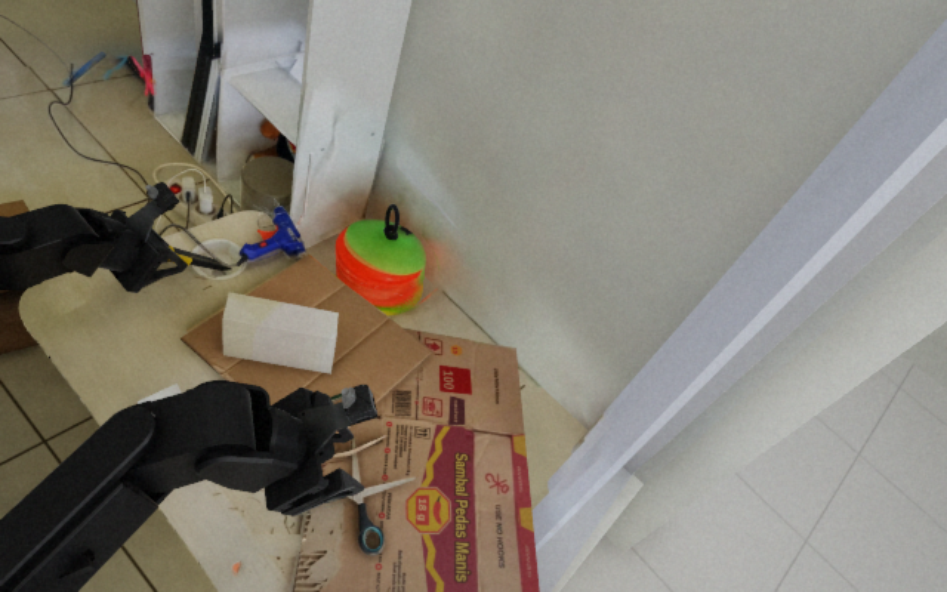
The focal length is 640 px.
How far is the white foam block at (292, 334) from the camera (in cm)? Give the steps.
Physical size ≈ 15.0 cm
Edges: (221, 322), (335, 342)
Size in pixels = √((335 - 221)² + (342 - 322)²) = 116 px
Distance = focal length × physical size / size in pixels = 640 × 15.0 / 116 = 82.8 cm
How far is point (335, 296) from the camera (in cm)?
99.9
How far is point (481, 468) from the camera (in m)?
0.889
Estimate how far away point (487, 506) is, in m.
0.857
